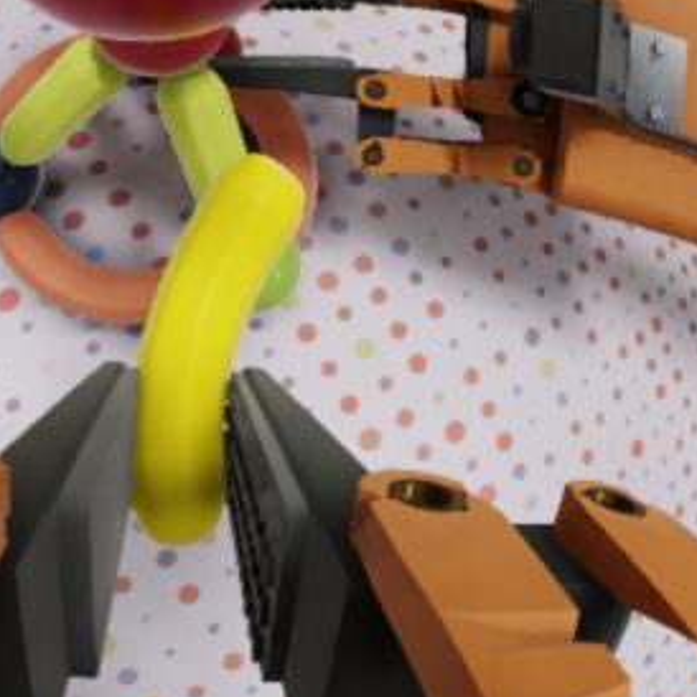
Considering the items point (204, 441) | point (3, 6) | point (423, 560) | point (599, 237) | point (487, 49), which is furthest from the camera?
point (599, 237)

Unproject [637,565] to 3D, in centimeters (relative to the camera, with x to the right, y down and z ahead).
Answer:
(2.1, 1.4, 3.6)

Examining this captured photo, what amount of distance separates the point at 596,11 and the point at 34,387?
195 millimetres

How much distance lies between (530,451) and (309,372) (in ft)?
0.341

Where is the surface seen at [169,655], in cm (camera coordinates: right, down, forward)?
(-6.0, 10.6, 17.2)

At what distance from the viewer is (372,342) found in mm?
221

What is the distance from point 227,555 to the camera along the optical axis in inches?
7.33

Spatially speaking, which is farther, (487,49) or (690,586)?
(487,49)

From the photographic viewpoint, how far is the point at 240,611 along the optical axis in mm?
184

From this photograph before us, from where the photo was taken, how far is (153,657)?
170 millimetres

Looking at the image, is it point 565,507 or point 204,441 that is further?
point 204,441

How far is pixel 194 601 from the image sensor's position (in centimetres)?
17.9

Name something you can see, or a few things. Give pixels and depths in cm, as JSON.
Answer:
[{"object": "straight stick", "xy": [80, 69], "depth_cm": 12.6}, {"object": "yellow curved stick", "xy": [181, 499], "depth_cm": 8.6}]

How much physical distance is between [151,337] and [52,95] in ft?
0.276

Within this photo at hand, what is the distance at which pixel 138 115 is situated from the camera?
8.10 inches

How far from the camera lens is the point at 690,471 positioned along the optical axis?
0.282m

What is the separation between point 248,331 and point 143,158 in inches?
3.08

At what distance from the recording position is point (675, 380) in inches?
11.25
